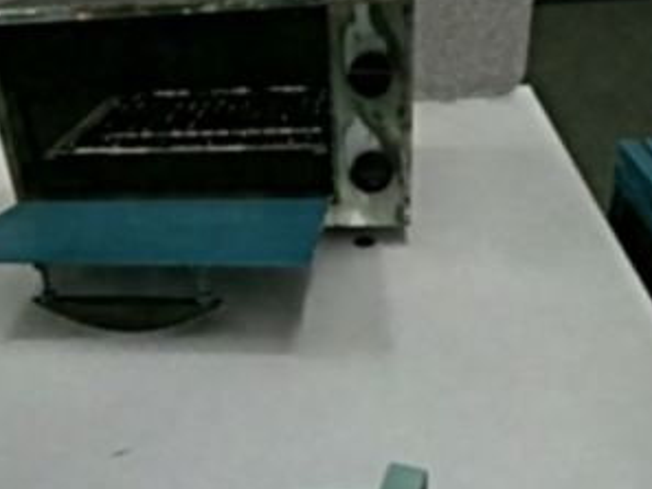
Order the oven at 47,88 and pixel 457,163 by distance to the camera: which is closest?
the oven at 47,88
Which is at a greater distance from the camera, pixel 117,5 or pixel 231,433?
pixel 117,5
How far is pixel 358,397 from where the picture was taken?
44.5cm
